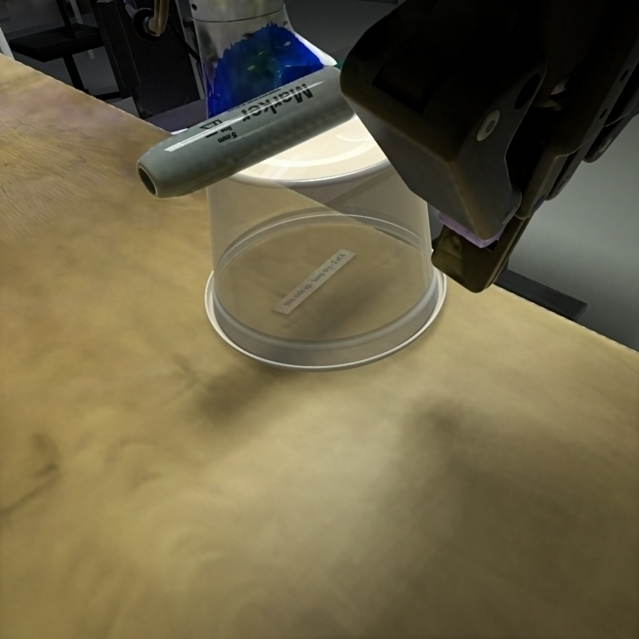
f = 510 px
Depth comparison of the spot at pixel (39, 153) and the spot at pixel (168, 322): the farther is the spot at pixel (39, 153).
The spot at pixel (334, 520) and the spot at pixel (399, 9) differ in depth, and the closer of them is the spot at pixel (399, 9).
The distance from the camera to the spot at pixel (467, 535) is 6 in.
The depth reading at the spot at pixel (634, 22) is 4 in.
